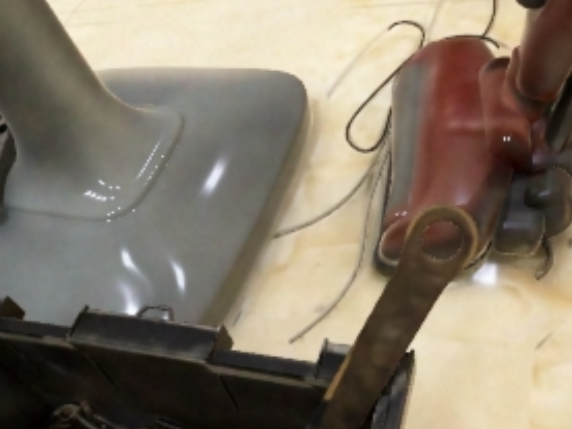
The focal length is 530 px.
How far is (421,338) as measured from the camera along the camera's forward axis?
1.299 ft

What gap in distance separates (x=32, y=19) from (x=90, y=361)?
0.264 meters

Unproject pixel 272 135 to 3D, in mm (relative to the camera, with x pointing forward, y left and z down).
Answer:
(550, 10, -70)

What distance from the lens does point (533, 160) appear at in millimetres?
416

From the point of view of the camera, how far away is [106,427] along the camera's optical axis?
0.391 meters

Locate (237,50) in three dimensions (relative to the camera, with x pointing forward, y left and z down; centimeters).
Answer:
(75.9, 5.9, -20.2)

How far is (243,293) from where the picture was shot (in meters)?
0.473

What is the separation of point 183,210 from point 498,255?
274 millimetres

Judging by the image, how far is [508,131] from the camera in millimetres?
421

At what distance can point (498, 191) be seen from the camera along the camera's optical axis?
41.1 centimetres

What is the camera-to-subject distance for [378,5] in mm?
750

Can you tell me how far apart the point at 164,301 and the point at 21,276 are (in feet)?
0.465

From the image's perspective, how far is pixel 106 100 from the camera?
506 millimetres

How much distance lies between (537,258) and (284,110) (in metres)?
0.291
